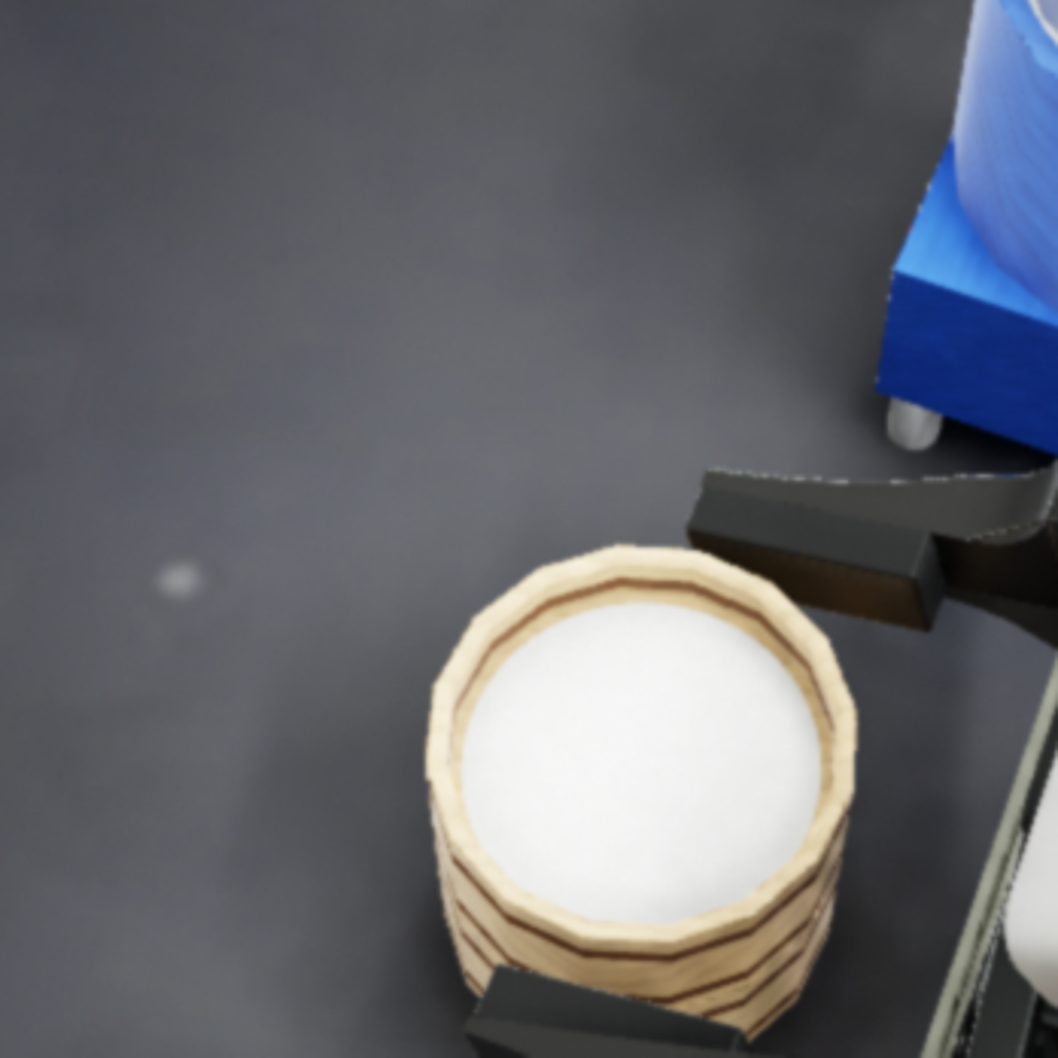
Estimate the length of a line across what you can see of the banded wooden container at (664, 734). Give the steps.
Physical span ≈ 7.2 cm
Opposite edges: (428, 737), (850, 807)
Span in the image = √((850 − 428)² + (807 − 737)²) = 428 px
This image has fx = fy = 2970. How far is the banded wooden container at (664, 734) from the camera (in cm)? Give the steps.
Depth = focal length × physical span / span in the image = 2970 × 7.2 / 428 = 50.0 cm
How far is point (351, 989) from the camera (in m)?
0.55
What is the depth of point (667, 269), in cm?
64.3
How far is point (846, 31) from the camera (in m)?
0.68
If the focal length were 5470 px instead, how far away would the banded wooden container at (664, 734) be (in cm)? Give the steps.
Depth = focal length × physical span / span in the image = 5470 × 7.2 / 428 = 92.0 cm
